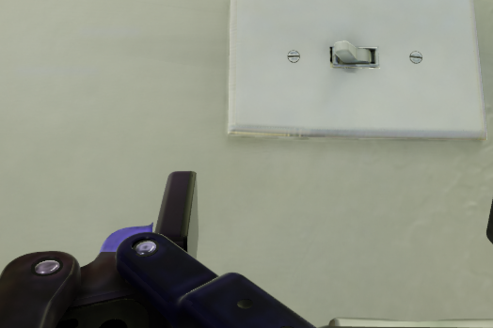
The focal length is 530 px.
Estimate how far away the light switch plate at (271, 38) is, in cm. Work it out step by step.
Actual span: about 12.3 cm
Edges: (229, 58), (479, 63)
Apparent span = sqrt((479 - 229)^2 + (63 - 58)^2) = 250 px
Distance = focal length * actual span / apparent span = 530 * 12.3 / 250 = 26.1 cm
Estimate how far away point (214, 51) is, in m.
0.264
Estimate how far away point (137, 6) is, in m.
0.268
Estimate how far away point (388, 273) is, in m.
0.241
